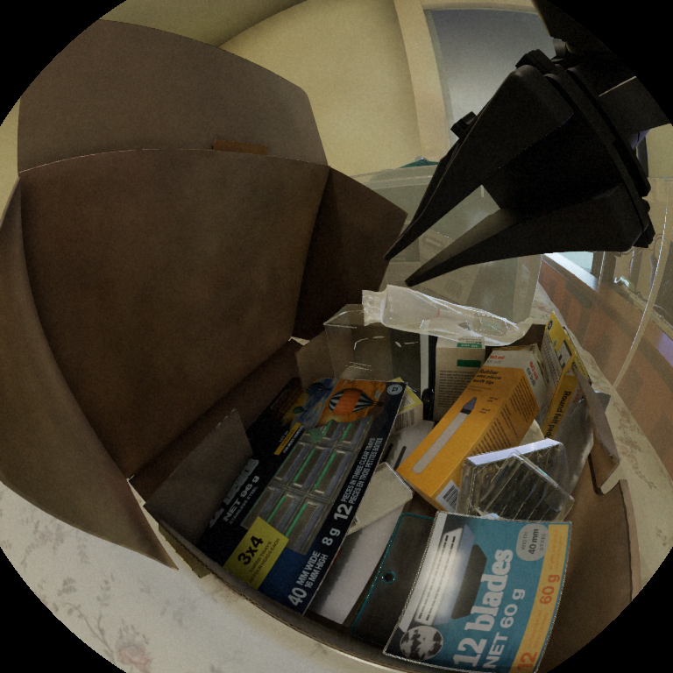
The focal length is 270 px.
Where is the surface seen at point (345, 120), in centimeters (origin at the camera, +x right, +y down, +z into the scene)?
(4.8, -112.6, 111.5)

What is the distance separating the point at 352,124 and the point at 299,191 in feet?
4.305

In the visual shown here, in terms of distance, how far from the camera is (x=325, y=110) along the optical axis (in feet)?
3.680

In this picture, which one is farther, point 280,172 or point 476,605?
point 280,172

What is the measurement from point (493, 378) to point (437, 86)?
1414mm

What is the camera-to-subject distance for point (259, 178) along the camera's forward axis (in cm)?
17.0

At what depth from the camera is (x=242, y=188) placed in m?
0.161

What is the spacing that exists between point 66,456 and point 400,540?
181 mm

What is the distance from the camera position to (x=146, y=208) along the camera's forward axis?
104mm

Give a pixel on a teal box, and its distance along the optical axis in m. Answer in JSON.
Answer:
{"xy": [444, 604], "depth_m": 0.077}

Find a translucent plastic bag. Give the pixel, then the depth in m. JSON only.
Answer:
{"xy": [447, 320], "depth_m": 0.236}

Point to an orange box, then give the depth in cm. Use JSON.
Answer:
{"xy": [475, 431], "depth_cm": 15.4}

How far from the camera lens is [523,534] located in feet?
0.291

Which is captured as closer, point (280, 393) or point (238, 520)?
point (238, 520)

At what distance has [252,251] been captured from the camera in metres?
0.212

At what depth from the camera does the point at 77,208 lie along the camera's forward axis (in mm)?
69

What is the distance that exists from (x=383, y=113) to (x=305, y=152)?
4.154 feet

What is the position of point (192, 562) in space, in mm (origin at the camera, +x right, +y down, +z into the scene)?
(-112, 175, 140)

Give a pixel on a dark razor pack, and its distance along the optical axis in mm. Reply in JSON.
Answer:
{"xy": [343, 418], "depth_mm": 221}

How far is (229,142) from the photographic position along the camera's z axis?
0.422 feet

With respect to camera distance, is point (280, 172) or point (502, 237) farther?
point (280, 172)
